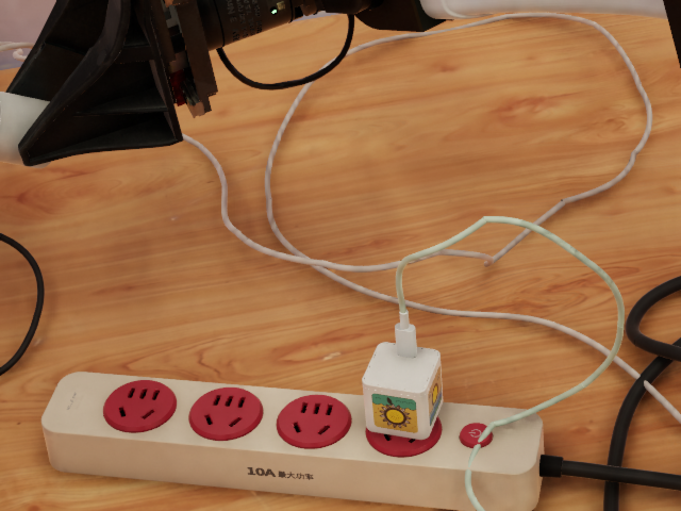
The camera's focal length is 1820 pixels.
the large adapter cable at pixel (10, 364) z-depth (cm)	98.8
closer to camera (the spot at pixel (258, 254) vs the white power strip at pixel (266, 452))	white power strip at pixel (266, 452)
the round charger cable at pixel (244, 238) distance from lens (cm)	101.2
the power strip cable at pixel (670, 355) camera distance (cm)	92.9
